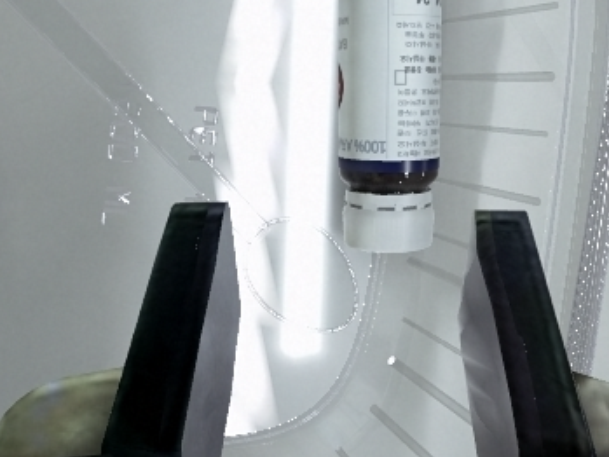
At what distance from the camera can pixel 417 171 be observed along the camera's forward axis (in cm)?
18.5

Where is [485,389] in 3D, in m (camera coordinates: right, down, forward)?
(0.020, 0.017, 0.090)

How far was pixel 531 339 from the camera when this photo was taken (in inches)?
3.36

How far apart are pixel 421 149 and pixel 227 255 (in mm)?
90

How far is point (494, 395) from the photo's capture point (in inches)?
3.41

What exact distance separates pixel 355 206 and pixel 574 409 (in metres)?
0.116

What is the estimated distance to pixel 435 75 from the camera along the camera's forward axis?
18.5 centimetres

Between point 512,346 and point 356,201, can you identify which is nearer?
point 512,346

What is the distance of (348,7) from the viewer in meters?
0.182

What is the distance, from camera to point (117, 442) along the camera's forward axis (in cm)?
7.8

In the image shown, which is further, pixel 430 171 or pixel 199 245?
pixel 430 171

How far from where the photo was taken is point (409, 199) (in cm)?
18.7

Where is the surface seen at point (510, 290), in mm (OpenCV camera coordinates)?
(23, 7, 91)

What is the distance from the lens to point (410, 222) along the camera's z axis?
0.188 m

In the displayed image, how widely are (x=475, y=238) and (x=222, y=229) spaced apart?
0.030m
